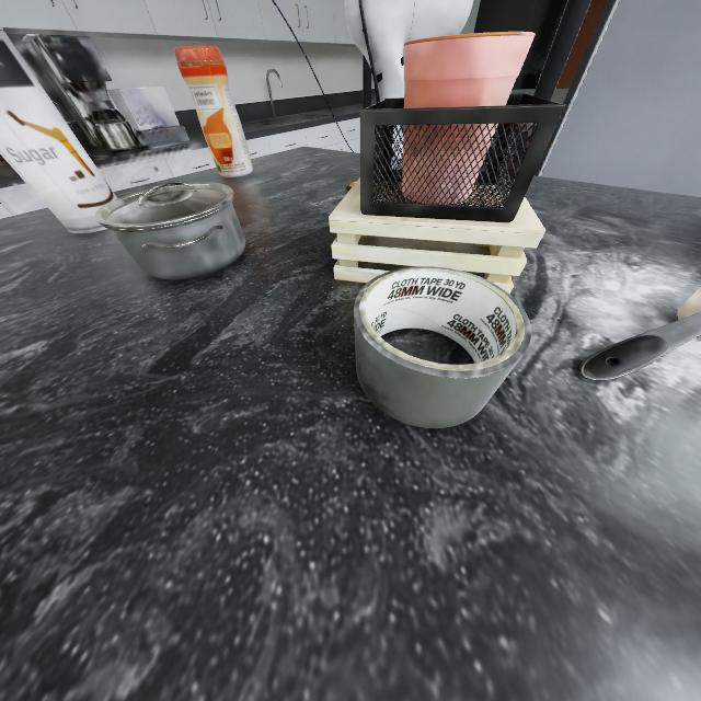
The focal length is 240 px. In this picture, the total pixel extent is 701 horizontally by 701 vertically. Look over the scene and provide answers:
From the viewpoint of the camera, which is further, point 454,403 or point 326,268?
point 326,268

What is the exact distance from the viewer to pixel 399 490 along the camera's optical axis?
0.379 ft

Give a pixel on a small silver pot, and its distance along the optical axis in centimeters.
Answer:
[208,246], 23.2 centimeters

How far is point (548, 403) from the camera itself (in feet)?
0.466

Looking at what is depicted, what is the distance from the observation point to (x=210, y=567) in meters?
0.099

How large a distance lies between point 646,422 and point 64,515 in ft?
0.993

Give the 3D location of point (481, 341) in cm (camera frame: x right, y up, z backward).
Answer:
(8.3, 0.6, -15.2)

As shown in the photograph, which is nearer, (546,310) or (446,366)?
(446,366)

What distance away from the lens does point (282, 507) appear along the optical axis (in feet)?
0.369

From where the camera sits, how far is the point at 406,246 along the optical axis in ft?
0.907

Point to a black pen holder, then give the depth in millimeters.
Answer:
[530,110], 130 millimeters

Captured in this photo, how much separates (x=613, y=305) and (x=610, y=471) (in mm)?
154

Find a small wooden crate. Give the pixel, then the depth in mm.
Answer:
(495, 233), 171 mm

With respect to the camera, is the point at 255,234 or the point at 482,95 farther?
the point at 255,234

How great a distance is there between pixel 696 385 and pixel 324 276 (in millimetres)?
273

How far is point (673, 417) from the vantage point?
134mm

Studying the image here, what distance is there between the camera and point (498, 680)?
78mm

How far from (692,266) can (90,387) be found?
51.8 centimetres

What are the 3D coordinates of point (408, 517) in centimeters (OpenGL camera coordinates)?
(2.6, -7.5, -10.8)

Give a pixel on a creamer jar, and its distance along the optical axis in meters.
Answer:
(215,112), 0.427 meters

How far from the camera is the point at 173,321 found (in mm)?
204
